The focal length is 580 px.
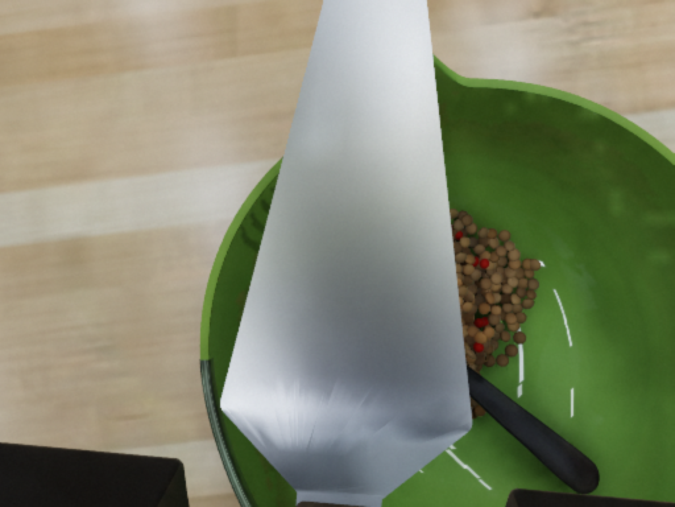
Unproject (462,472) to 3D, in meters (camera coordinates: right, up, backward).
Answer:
(0.056, -0.098, -0.260)

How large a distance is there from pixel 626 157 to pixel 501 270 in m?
0.080

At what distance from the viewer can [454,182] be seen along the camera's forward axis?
25.8 centimetres

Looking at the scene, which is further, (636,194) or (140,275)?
(140,275)

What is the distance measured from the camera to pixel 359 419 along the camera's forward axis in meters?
0.139

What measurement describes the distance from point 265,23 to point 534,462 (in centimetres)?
24.3

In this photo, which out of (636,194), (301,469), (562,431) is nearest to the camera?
(301,469)

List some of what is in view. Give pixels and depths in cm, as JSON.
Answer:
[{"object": "grey spatula", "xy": [386, 369], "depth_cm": 14.1}]

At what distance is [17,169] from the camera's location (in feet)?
0.948

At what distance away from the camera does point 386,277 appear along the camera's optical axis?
14.5 cm

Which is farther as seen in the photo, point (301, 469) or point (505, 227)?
point (505, 227)

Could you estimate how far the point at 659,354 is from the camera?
0.771 ft

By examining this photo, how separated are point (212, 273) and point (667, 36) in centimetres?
24.8

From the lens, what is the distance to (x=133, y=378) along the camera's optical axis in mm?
284

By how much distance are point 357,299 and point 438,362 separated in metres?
0.025

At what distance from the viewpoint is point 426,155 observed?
150mm

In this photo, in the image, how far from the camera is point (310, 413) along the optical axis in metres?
0.140

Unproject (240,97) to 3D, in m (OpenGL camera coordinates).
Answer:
(-0.048, 0.078, -0.287)
